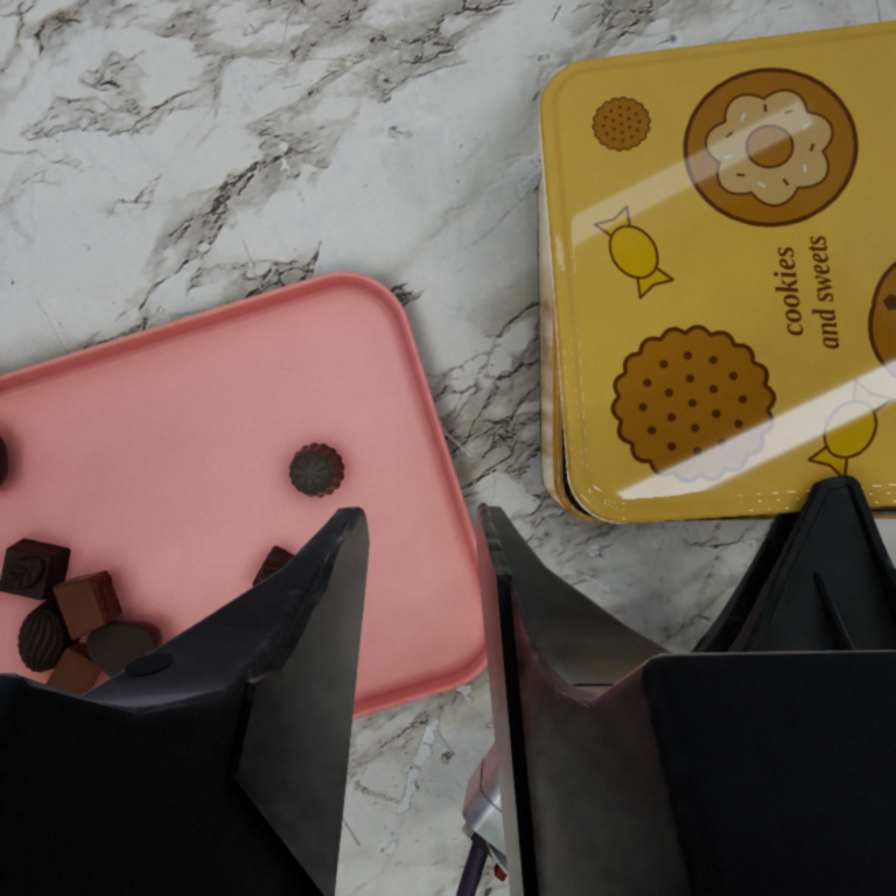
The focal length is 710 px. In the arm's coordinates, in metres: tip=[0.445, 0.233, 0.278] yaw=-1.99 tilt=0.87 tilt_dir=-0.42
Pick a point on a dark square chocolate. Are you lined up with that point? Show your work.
Dark square chocolate: at (30, 574)
Where the gripper would land if it went straight down: (443, 451)
Error right in the image ≈ -0.210 m
Error up in the image ≈ -0.055 m
Image right, in the arm's axes = (cos(yaw), sin(yaw)) = (cos(-1.99), sin(-1.99)) = (-0.407, -0.913)
Image up, in the arm's axes = (-sin(yaw), cos(yaw)) = (0.913, -0.407)
Move = error right * image right + error up * image up = -0.210 * (-0.407, -0.913) + (-0.055) * (0.913, -0.407) = (0.035, 0.214) m
Goal = tip + move = (0.445, 0.233) + (0.035, 0.214) = (0.480, 0.447) m
Length of the move = sqrt(0.035^2 + 0.214^2) = 0.217 m
Lined up (within 0.02 m)? 0.217 >= 0.02, so no
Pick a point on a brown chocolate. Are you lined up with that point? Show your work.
Brown chocolate: at (91, 596)
Where the gripper would land if it went straight down: (443, 451)
Error right in the image ≈ -0.177 m
Error up in the image ≈ -0.066 m
Image right, in the arm's axes = (cos(yaw), sin(yaw)) = (cos(-1.99), sin(-1.99)) = (-0.407, -0.913)
Image up, in the arm's axes = (-sin(yaw), cos(yaw)) = (0.913, -0.407)
Move = error right * image right + error up * image up = -0.177 * (-0.407, -0.913) + (-0.066) * (0.913, -0.407) = (0.012, 0.188) m
Goal = tip + move = (0.445, 0.233) + (0.012, 0.188) = (0.457, 0.421) m
Length of the move = sqrt(0.012^2 + 0.188^2) = 0.188 m
Lined up (within 0.02 m)? 0.188 >= 0.02, so no
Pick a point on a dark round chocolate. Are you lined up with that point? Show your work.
Dark round chocolate: at (313, 464)
Where the gripper would land if it went straight down: (443, 451)
Error right in the image ≈ -0.065 m
Error up in the image ≈ -0.004 m
Image right, in the arm's axes = (cos(yaw), sin(yaw)) = (cos(-1.99), sin(-1.99)) = (-0.407, -0.913)
Image up, in the arm's axes = (-sin(yaw), cos(yaw)) = (0.913, -0.407)
Move = error right * image right + error up * image up = -0.065 * (-0.407, -0.913) + (-0.004) * (0.913, -0.407) = (0.023, 0.061) m
Goal = tip + move = (0.445, 0.233) + (0.023, 0.061) = (0.468, 0.294) m
Length of the move = sqrt(0.023^2 + 0.061^2) = 0.065 m
Lined up (within 0.02 m)? 0.065 >= 0.02, so no
